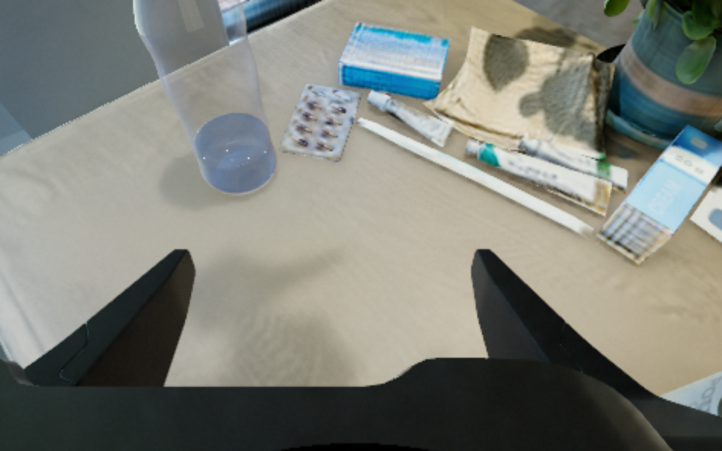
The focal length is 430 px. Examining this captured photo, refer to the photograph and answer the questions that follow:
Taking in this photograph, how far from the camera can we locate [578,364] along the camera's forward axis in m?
0.090

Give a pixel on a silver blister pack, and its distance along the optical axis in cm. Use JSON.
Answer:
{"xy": [335, 110], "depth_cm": 43.1}

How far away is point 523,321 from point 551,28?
0.530 m

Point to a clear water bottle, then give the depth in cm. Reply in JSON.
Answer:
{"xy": [225, 147], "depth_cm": 31.9}

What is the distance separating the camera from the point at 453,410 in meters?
0.018

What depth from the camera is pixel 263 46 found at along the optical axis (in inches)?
19.22

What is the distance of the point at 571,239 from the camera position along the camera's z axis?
35.7 centimetres

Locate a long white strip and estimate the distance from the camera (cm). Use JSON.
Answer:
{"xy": [516, 196], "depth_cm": 37.2}

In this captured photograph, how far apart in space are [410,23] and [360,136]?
199 millimetres

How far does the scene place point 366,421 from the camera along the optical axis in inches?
0.67

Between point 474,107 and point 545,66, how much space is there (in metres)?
0.083

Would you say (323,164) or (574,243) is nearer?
(574,243)

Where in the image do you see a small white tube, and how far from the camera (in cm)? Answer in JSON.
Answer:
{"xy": [442, 135], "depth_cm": 41.3}

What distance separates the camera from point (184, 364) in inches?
11.56

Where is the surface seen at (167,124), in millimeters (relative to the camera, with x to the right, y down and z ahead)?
(-190, -99, 418)

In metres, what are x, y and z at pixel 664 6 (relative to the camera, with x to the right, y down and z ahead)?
(0.247, -0.178, 0.352)

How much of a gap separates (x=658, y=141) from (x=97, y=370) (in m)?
0.466

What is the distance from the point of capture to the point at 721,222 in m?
0.367

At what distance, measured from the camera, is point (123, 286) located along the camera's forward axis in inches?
12.75

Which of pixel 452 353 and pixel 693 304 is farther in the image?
pixel 693 304

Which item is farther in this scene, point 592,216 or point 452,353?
point 592,216
